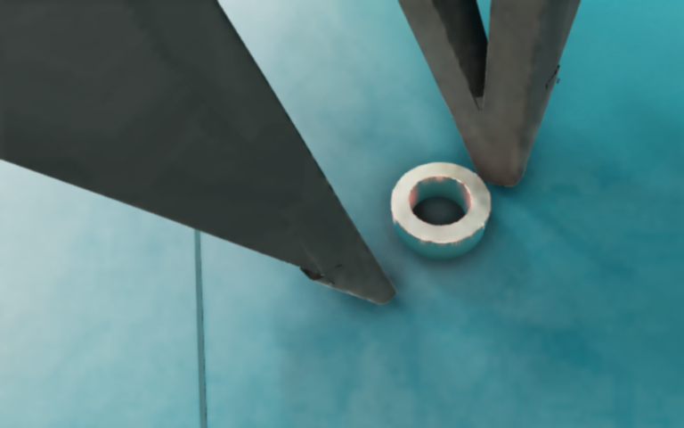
Depth reading at the thick silvery-white ring at x=474, y=226 (centimetres)?
=> 7.9 cm.
Find the distance between the surface at x=376, y=168 and the camera. Measure in centimetres.
=> 10.8 cm.
From where the camera sits, does the surface at x=29, y=151 lie nearer than the surface at x=419, y=155? (yes/no)
=> Yes.
Next, the distance between the surface at x=360, y=204 and the thick silvery-white ring at x=474, y=226. Measure in centimetres.
=> 3.5 cm.
The surface at x=360, y=204: less than 5 cm from camera? (yes/no)
=> No.
Which is further into the scene, the surface at x=651, y=48 or the surface at x=506, y=113?
=> The surface at x=651, y=48.
